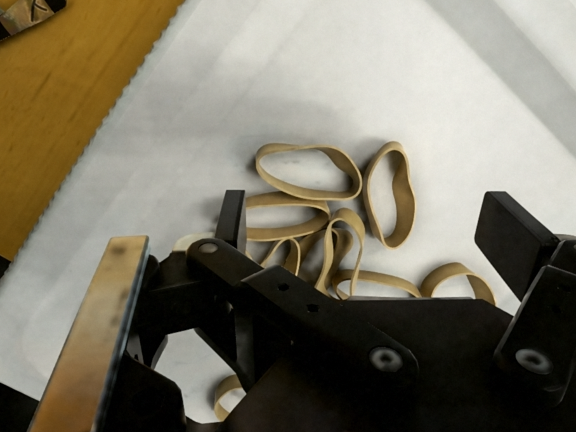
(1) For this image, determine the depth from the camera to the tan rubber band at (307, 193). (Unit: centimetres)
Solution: approximately 21.7 centimetres
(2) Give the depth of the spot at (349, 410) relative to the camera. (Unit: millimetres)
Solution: approximately 76 millimetres
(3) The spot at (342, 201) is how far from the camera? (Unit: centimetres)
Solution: approximately 22.7 centimetres
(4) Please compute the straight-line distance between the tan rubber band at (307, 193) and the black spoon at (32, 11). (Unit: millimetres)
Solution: approximately 255 millimetres
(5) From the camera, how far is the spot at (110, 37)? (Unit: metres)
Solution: approximately 0.331 metres
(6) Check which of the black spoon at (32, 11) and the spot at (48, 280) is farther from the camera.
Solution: the black spoon at (32, 11)
